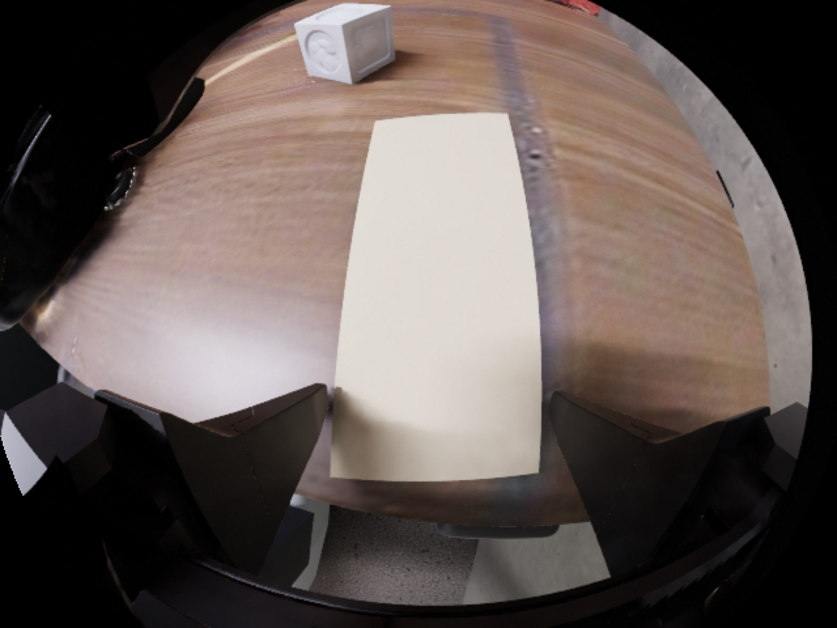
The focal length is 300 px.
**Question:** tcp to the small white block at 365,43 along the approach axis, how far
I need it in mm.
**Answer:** 92 mm

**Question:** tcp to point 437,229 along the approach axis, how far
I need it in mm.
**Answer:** 39 mm

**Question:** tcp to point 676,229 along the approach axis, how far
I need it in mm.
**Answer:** 53 mm

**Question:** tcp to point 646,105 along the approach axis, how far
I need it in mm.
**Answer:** 134 mm

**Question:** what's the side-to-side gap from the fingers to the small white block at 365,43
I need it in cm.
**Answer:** Left by 4.9 cm

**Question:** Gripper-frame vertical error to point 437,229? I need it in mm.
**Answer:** Up by 65 mm

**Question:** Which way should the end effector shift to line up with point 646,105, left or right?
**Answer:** Right

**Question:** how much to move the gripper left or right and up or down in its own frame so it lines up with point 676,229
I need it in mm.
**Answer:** Right by 158 mm; up by 80 mm

